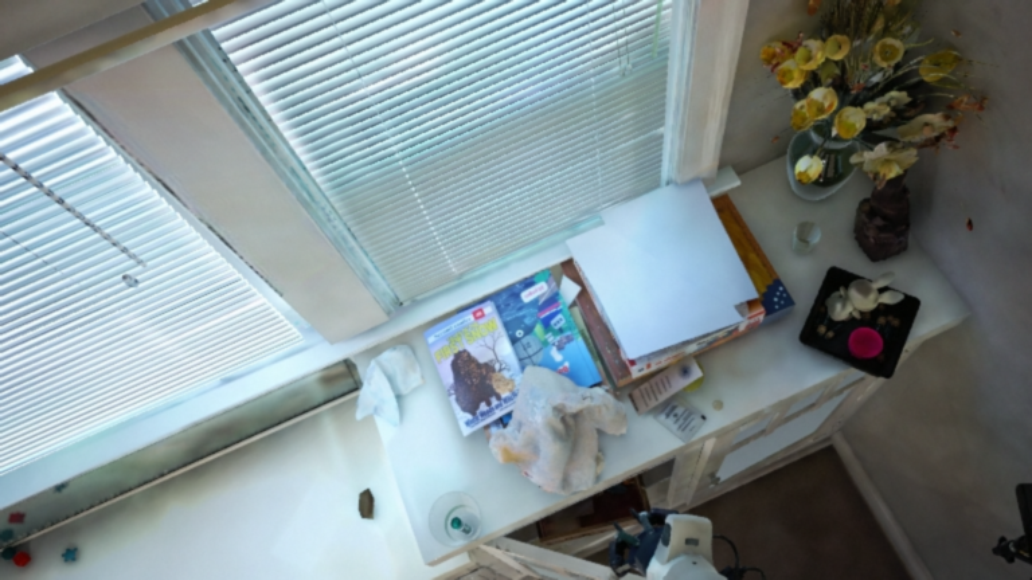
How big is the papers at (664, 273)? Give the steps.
Physical span ≈ 30.5 cm
Endpoints: (629, 201), (697, 339)
Span in pixels = √((697 - 629)² + (339 - 201)²) = 154 px
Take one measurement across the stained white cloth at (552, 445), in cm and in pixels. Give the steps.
Physical span ≈ 19.1 cm
Endpoints: (534, 483), (582, 386)
Span in pixels = √((582 - 534)² + (483 - 386)²) = 108 px
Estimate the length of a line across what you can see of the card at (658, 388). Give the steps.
Physical span ≈ 15.0 cm
Endpoints: (633, 405), (697, 363)
Span in pixels = √((697 - 633)² + (405 - 363)²) = 77 px
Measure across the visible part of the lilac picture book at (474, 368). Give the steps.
Physical span ≈ 15.2 cm
Endpoints: (443, 382), (514, 352)
Span in pixels = √((514 - 443)² + (382 - 352)²) = 77 px
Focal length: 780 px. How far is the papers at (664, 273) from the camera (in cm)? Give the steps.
Distance from the camera = focal length · physical span / span in pixels = 780 · 30.5 / 154 = 154.5 cm
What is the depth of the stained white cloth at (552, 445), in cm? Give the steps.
Distance from the camera = focal length · physical span / span in pixels = 780 · 19.1 / 108 = 137.9 cm
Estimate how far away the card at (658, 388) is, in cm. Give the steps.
Distance from the camera = focal length · physical span / span in pixels = 780 · 15.0 / 77 = 151.9 cm
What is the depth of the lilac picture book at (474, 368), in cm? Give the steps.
Distance from the camera = focal length · physical span / span in pixels = 780 · 15.2 / 77 = 154.0 cm
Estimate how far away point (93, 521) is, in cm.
175.2
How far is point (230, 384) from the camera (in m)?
1.535
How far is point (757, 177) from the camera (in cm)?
163.8
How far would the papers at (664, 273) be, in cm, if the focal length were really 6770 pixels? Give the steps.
Distance from the camera = focal length · physical span / span in pixels = 6770 · 30.5 / 154 = 1340.8 cm
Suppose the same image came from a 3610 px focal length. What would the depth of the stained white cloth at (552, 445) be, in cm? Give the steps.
Distance from the camera = focal length · physical span / span in pixels = 3610 · 19.1 / 108 = 638.4 cm
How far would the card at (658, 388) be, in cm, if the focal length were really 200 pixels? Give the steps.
Distance from the camera = focal length · physical span / span in pixels = 200 · 15.0 / 77 = 39.0 cm
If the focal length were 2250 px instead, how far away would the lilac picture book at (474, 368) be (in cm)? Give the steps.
Distance from the camera = focal length · physical span / span in pixels = 2250 · 15.2 / 77 = 444.2 cm
